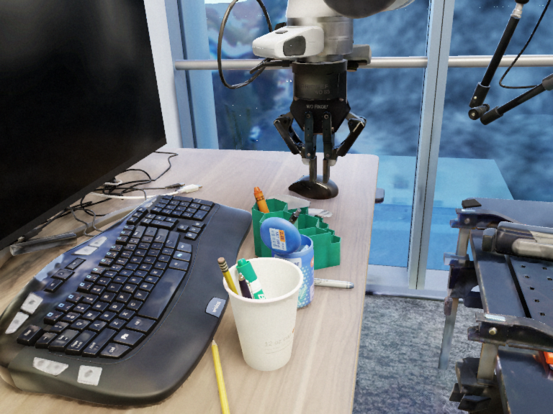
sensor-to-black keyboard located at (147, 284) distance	25 in.
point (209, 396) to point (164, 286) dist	7 in.
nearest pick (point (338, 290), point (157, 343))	Point (157, 343).
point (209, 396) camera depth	20 in.
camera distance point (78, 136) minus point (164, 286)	6 in.
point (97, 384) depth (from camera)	19 in.
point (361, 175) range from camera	43 in.
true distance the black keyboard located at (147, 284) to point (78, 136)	12 in.
